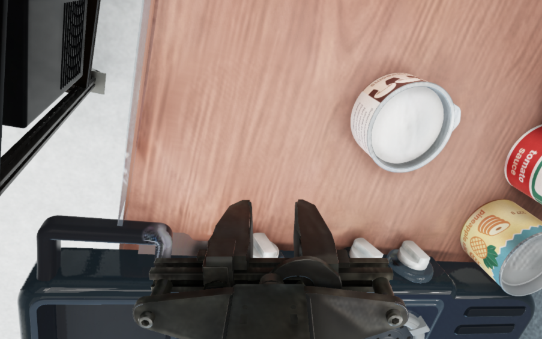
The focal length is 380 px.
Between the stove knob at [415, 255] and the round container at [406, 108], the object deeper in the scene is the stove knob.
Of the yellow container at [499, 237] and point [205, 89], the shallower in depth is point [205, 89].
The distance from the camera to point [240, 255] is 153 millimetres.
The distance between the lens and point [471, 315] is 349 millimetres.
